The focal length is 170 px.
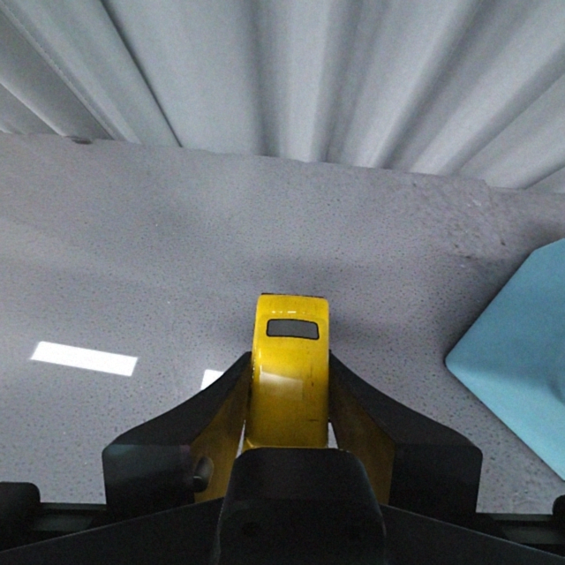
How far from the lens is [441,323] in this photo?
20.2cm

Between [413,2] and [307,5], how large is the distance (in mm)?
98

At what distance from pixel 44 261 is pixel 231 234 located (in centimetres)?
25.8

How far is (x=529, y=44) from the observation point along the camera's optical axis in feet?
0.503

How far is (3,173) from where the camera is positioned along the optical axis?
0.278m

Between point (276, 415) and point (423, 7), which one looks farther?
point (423, 7)

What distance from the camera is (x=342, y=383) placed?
0.233 ft

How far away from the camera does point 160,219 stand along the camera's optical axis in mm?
249

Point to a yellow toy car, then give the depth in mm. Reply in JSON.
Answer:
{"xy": [283, 400], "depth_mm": 70}

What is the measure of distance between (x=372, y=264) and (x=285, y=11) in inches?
11.24

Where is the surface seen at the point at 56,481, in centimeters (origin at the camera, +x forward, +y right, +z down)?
(16.4, -22.0, 19.4)

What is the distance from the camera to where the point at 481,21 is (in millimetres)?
175

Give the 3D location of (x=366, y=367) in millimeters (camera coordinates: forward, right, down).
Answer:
(189, 95, 96)

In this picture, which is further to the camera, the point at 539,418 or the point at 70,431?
the point at 70,431

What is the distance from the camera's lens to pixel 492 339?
161 mm

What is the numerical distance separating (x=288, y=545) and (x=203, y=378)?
20.4 cm

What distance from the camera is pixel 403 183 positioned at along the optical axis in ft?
0.863

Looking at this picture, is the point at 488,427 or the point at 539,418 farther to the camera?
the point at 488,427
